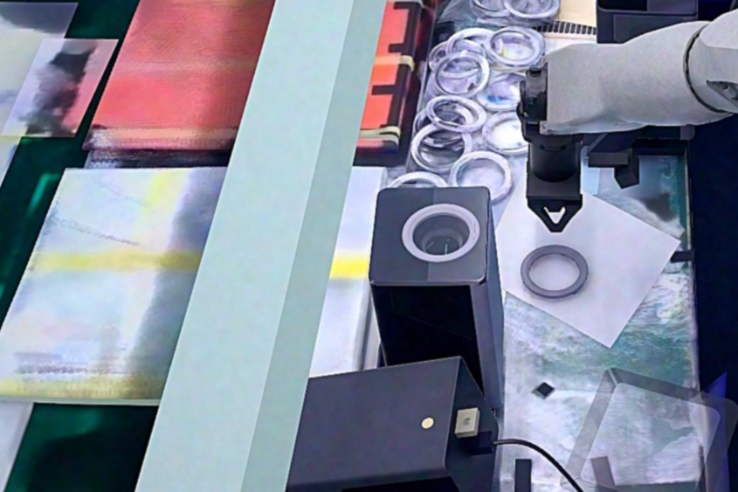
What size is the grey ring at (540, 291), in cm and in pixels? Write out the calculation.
Real span ≈ 8.5 cm
Opposite edges: (520, 271), (587, 271)
Span in the image = 587 - 520 = 67 px
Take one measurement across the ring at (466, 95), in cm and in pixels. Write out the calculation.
Real span ≈ 8.6 cm
Opposite edges: (433, 70), (489, 76)
Span in the image = sqrt((489 - 433)^2 + (76 - 70)^2) = 56 px
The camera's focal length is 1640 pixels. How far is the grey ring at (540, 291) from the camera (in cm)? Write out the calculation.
Depth = focal length * real span / span in the image = 1640 * 8.5 / 67 = 208.1 cm
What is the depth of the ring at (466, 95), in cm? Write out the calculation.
Depth = focal length * real span / span in the image = 1640 * 8.6 / 56 = 251.9 cm
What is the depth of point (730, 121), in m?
3.278
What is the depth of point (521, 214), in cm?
216.7
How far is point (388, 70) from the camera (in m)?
2.352
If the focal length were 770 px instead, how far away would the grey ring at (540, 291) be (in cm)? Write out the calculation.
Depth = focal length * real span / span in the image = 770 * 8.5 / 67 = 97.7 cm
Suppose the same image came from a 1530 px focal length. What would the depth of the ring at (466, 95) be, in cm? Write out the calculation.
Depth = focal length * real span / span in the image = 1530 * 8.6 / 56 = 235.0 cm
